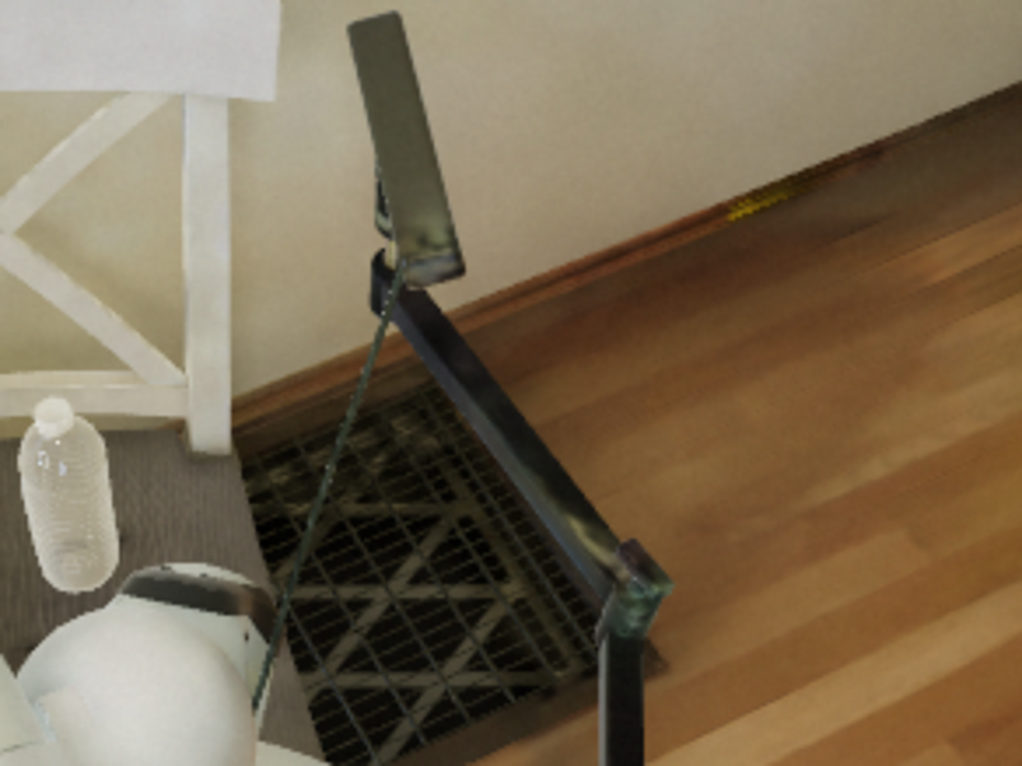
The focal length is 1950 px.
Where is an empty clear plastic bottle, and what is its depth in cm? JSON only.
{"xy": [92, 550], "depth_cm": 146.8}
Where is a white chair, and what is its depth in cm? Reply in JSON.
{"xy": [225, 36], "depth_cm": 133.9}
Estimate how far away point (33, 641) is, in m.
1.493
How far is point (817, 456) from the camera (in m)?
2.218
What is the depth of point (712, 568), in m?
2.122
